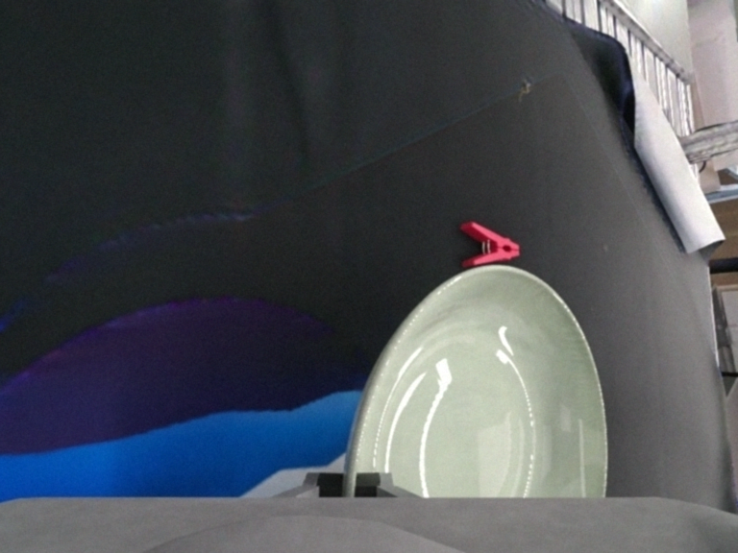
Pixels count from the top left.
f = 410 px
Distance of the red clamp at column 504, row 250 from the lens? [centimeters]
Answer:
Maybe 32.0 centimeters.
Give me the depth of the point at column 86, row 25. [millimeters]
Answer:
Its depth is about 173 millimeters.
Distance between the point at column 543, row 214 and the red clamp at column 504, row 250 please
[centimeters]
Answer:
approx 7.6 centimeters
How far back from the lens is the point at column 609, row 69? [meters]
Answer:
Approximately 0.457 meters.
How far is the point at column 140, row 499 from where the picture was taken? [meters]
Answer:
The point at column 140, row 499 sits about 0.114 meters away.
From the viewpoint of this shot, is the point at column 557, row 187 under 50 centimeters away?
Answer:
yes
